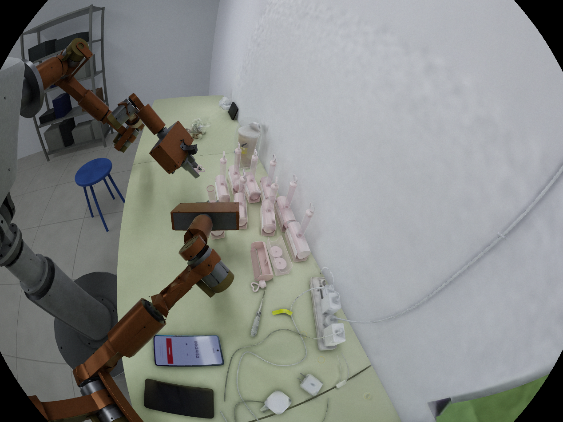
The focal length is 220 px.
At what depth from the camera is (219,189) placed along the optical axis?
72.1cm

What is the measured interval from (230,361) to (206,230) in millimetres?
314

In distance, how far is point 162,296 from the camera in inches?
11.84

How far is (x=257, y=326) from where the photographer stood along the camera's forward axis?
18.72 inches

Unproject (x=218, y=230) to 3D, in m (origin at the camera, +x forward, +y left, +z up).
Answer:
(0.467, 0.140, -0.042)

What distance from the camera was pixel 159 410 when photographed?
0.271 metres

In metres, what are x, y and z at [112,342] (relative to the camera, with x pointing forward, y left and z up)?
(0.218, 0.262, -0.205)

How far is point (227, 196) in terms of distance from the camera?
2.347 ft

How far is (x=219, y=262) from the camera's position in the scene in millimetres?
339

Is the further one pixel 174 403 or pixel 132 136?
pixel 132 136

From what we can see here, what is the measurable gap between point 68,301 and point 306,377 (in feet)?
2.454

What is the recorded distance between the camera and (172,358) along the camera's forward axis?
0.371 meters

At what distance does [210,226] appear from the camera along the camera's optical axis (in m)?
0.414

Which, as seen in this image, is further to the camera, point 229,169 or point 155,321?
point 229,169

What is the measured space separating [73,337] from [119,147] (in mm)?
878

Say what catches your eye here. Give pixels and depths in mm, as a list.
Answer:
- clear pink shell (281, 245): 658 mm
- phone (186, 350): 394 mm
- pink cylinder (221, 186): 731 mm

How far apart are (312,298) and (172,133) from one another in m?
0.595
